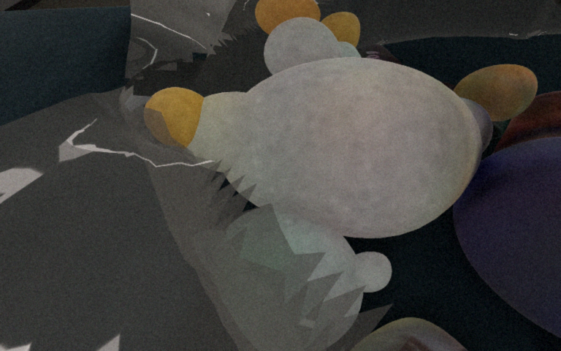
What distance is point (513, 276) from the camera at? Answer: 0.070 m
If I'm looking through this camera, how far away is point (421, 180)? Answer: 0.075 m
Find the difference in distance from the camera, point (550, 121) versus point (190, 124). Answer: 0.021 m
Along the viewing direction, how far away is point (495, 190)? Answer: 0.079 m
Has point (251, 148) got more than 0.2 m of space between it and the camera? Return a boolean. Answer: false
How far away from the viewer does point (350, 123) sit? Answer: 0.074 m
